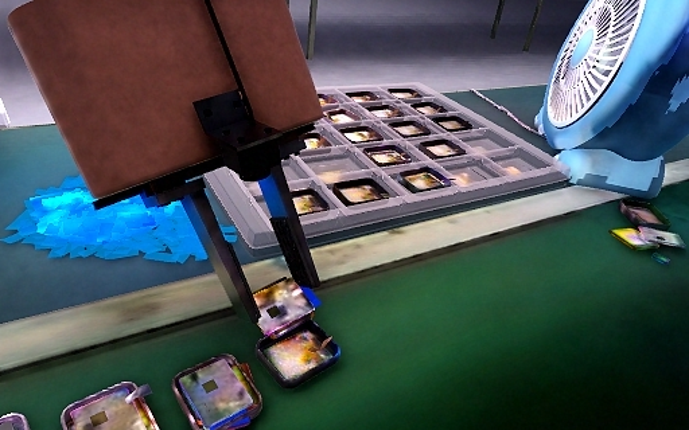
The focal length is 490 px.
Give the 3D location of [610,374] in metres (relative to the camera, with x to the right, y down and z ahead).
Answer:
(0.184, 0.110, 0.343)

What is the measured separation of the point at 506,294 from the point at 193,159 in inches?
10.61

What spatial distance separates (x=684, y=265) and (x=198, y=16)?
1.565 feet

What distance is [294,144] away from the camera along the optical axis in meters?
0.306

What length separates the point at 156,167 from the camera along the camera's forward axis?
25.6 centimetres

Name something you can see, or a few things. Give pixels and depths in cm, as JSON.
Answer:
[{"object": "grey tray", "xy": [318, 161], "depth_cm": 52.3}]

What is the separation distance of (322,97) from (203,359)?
0.450 meters

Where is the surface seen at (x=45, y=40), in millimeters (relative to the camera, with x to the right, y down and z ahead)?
(-141, -82, 233)

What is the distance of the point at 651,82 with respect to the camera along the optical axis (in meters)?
0.484

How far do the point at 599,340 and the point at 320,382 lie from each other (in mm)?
215

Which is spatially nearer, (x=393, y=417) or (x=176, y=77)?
(x=176, y=77)

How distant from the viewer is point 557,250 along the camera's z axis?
1.528 ft

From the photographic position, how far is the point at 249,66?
0.933 ft

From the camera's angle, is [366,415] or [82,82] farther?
[366,415]

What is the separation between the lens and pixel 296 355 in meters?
0.319

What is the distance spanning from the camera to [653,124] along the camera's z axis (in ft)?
1.679

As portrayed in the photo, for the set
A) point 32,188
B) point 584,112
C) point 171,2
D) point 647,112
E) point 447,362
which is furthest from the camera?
point 584,112

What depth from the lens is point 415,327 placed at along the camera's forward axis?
0.358 metres
